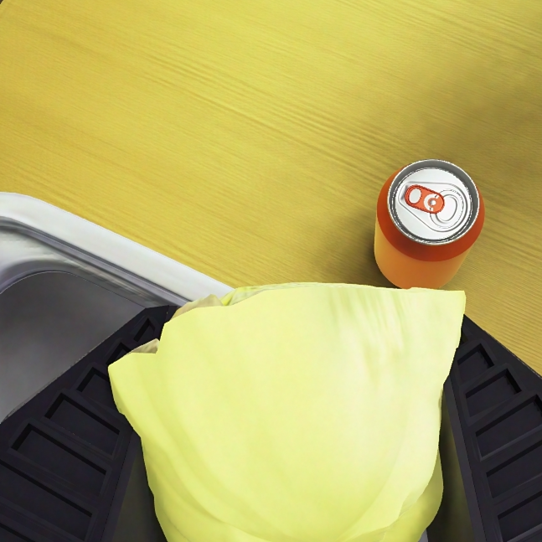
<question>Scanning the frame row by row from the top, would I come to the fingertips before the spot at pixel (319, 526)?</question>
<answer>yes</answer>
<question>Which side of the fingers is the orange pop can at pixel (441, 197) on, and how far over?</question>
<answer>0.074 m right</answer>
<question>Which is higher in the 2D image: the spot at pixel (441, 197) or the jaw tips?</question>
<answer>the spot at pixel (441, 197)</answer>
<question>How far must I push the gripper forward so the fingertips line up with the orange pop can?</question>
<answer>approx. 0.247 m</answer>
